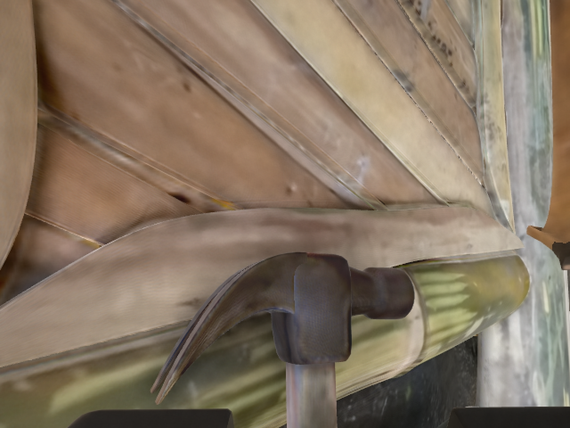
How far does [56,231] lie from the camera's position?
14.3 cm

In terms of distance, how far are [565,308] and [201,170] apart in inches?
13.61

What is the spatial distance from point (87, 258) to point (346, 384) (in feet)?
0.46

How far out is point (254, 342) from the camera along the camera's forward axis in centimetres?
16.8

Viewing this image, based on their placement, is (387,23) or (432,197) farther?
(432,197)

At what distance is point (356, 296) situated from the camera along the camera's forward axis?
0.16 metres

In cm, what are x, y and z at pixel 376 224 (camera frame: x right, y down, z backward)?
(5.1, 0.6, -22.2)

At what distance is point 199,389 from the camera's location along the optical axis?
150mm

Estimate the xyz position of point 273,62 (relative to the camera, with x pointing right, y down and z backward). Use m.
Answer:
(-0.005, -0.073, -0.192)

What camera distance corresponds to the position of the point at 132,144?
15.3cm

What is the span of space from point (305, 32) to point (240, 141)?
73 mm

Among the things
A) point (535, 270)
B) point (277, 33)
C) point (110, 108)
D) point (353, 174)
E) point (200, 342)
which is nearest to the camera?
point (200, 342)

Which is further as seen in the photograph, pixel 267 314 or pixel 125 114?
pixel 267 314

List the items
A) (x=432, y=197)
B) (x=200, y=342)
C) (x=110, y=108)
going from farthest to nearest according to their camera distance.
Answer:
1. (x=432, y=197)
2. (x=110, y=108)
3. (x=200, y=342)

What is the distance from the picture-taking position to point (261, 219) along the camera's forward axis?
176 mm

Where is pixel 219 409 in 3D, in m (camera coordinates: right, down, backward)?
(-0.008, 0.024, -0.049)

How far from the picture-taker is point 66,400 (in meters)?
0.13

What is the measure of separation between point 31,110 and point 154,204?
5.2 centimetres

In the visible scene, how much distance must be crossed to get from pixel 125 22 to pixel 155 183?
6.3 cm

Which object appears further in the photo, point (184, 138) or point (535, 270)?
point (535, 270)

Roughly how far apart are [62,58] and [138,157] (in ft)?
0.14

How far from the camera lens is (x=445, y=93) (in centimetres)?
28.5

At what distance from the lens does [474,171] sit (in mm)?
322
